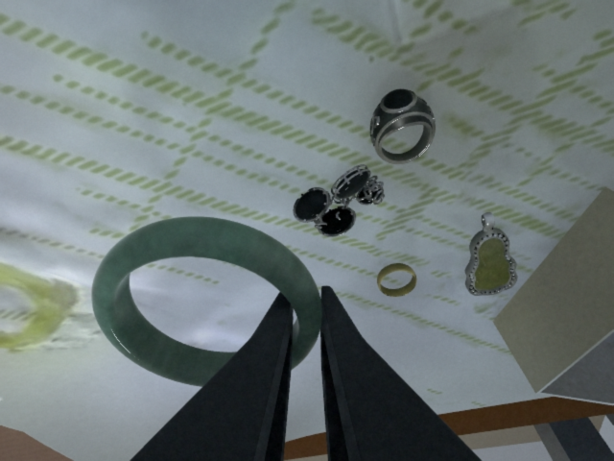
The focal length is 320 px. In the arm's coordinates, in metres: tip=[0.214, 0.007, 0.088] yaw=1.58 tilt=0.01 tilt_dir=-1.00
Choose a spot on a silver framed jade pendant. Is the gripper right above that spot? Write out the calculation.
Silver framed jade pendant: pixel (489, 253)
Going straight down, the gripper lands at: (308, 222)
Error right in the picture ~ 0.094 m
Error up in the picture ~ -0.019 m
Picture right, in the arm's axes = (cos(yaw), sin(yaw)) = (cos(1.58), sin(1.58)) = (-0.009, 1.000)
Picture up, in the arm's axes = (-sin(yaw), cos(yaw)) = (-1.000, -0.009)
Move = error right * picture right + error up * picture up = 0.094 * (-0.009, 1.000) + (-0.019) * (-1.000, -0.009) = (0.018, 0.094) m
Target = tip + move = (0.214, 0.007) + (0.018, 0.094) = (0.232, 0.101) m
Distance to move = sqrt(0.018**2 + 0.094**2) = 0.096 m
Lined up (within 0.02 m)? 0.096 >= 0.02, so no
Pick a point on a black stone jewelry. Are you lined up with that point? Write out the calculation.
Black stone jewelry: pixel (310, 208)
Going straight down, the gripper lands at: (308, 222)
Error right in the picture ~ 0.001 m
Error up in the picture ~ 0.008 m
Picture right, in the arm's axes = (cos(yaw), sin(yaw)) = (cos(1.58), sin(1.58)) = (-0.009, 1.000)
Picture up, in the arm's axes = (-sin(yaw), cos(yaw)) = (-1.000, -0.009)
Move = error right * picture right + error up * picture up = 0.001 * (-0.009, 1.000) + 0.008 * (-1.000, -0.009) = (-0.008, 0.001) m
Target = tip + move = (0.214, 0.007) + (-0.008, 0.001) = (0.206, 0.008) m
Distance to move = sqrt((-0.008)**2 + 0.001**2) = 0.008 m
Lined up (within 0.02 m)? 0.008 < 0.02, so yes
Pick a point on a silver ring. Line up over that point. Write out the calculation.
Silver ring: pixel (391, 112)
Going straight down, the gripper lands at: (308, 222)
Error right in the picture ~ 0.030 m
Error up in the picture ~ 0.053 m
Picture right, in the arm's axes = (cos(yaw), sin(yaw)) = (cos(1.58), sin(1.58)) = (-0.009, 1.000)
Picture up, in the arm's axes = (-sin(yaw), cos(yaw)) = (-1.000, -0.009)
Move = error right * picture right + error up * picture up = 0.030 * (-0.009, 1.000) + 0.053 * (-1.000, -0.009) = (-0.053, 0.030) m
Target = tip + move = (0.214, 0.007) + (-0.053, 0.030) = (0.161, 0.037) m
Distance to move = sqrt((-0.053)**2 + 0.030**2) = 0.061 m
Lined up already (within 0.02 m)? 0.061 >= 0.02, so no
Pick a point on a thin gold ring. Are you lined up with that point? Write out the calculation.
Thin gold ring: pixel (390, 291)
Going straight down, the gripper lands at: (308, 222)
Error right in the picture ~ 0.049 m
Error up in the picture ~ -0.050 m
Picture right, in the arm's axes = (cos(yaw), sin(yaw)) = (cos(1.58), sin(1.58)) = (-0.009, 1.000)
Picture up, in the arm's axes = (-sin(yaw), cos(yaw)) = (-1.000, -0.009)
Move = error right * picture right + error up * picture up = 0.049 * (-0.009, 1.000) + (-0.050) * (-1.000, -0.009) = (0.050, 0.049) m
Target = tip + move = (0.214, 0.007) + (0.050, 0.049) = (0.264, 0.056) m
Distance to move = sqrt(0.050**2 + 0.049**2) = 0.070 m
Lined up (within 0.02 m)? 0.070 >= 0.02, so no
